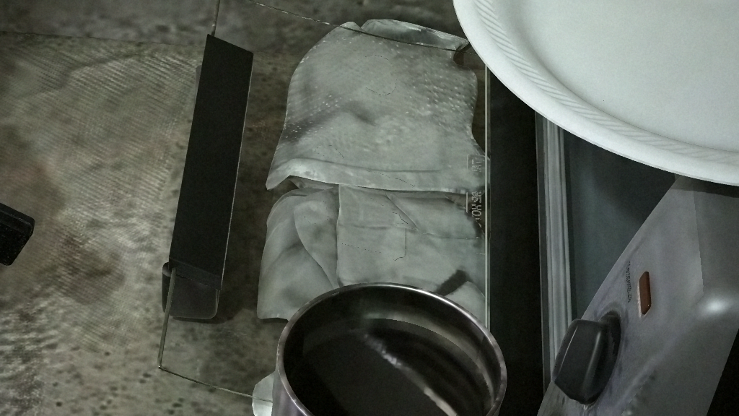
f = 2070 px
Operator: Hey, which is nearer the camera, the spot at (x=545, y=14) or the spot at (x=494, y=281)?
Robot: spot at (x=545, y=14)
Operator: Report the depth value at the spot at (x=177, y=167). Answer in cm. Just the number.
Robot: 105.8
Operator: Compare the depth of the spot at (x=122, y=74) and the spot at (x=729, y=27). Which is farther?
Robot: spot at (x=122, y=74)
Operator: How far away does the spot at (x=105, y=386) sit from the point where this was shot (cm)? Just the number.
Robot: 94.1
